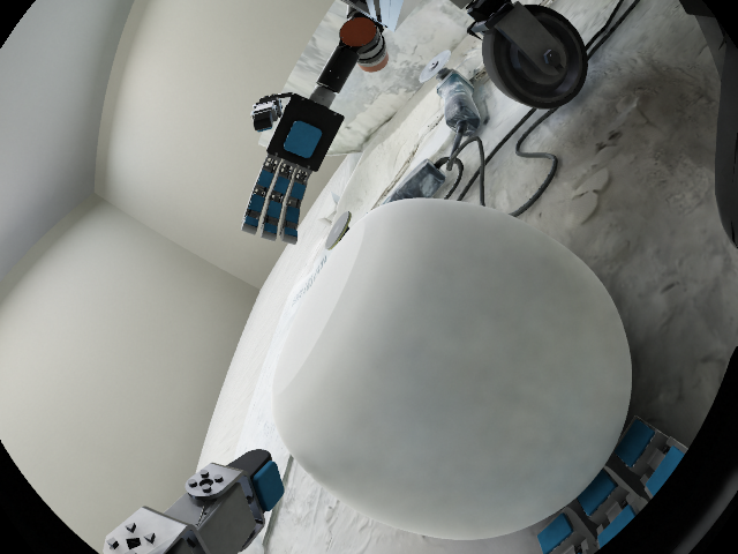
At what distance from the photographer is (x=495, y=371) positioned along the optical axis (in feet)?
0.299

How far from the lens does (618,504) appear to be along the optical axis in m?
0.081

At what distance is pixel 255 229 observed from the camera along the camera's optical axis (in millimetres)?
442

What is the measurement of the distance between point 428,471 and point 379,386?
0.038 meters

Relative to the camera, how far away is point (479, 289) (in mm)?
103

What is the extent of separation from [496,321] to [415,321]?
0.094 ft

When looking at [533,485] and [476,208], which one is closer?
[533,485]

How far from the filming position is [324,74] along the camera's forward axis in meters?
0.418

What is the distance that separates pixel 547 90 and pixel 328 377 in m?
0.421

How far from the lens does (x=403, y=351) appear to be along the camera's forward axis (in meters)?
0.097

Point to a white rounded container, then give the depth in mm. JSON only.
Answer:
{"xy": [432, 358], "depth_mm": 95}

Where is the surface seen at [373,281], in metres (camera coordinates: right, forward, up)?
(0.002, 0.113, -0.002)

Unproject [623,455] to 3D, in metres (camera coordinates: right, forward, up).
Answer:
(0.133, 0.096, -0.094)

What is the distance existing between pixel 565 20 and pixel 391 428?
437 millimetres

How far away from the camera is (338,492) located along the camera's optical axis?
4.52 inches

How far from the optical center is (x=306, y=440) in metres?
0.112
